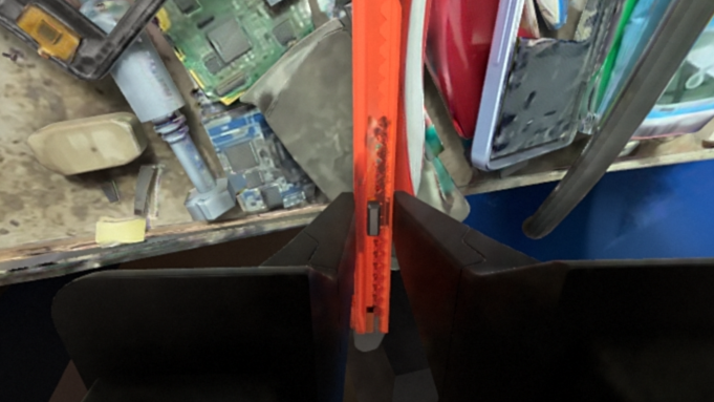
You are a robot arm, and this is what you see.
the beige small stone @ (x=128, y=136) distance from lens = 0.120 metres
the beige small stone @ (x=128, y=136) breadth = 0.019 metres
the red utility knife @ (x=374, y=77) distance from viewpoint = 0.090 metres
